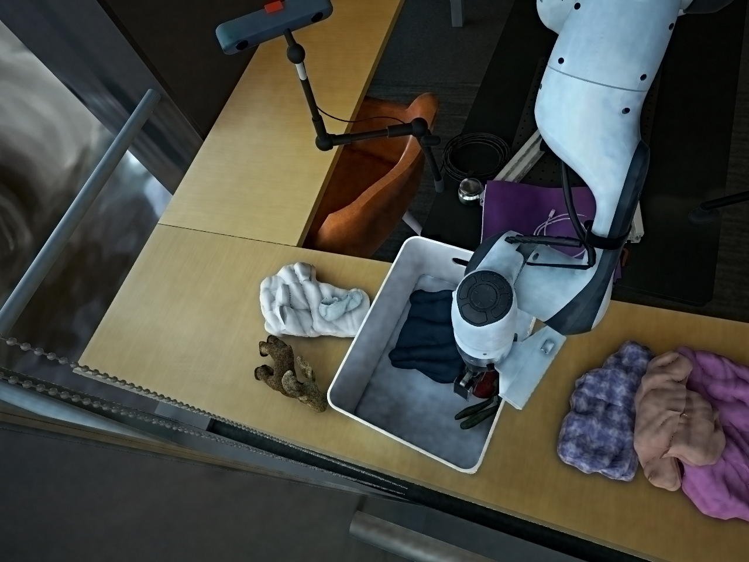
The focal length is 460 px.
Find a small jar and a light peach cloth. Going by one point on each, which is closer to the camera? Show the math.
Small jar: pixel (470, 197), depth ≈ 109.1 cm
Light peach cloth: pixel (684, 425), depth ≈ 74.9 cm
Depths: 74.9 < 109.1
Closer to the camera: light peach cloth
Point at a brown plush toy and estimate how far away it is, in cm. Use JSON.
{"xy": [282, 363], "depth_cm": 96.9}
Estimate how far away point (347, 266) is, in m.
1.133
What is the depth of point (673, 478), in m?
0.742
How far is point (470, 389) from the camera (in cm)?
75.9
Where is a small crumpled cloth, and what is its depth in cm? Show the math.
Pixel: (330, 306)
Opposite edges: (320, 313), (361, 293)
Apparent span = √((361 - 320)² + (313 - 293)²) = 46 px
Actual span ≈ 10.3 cm
Depth = focal length × actual span / apparent span = 460 × 10.3 / 46 = 103.0 cm
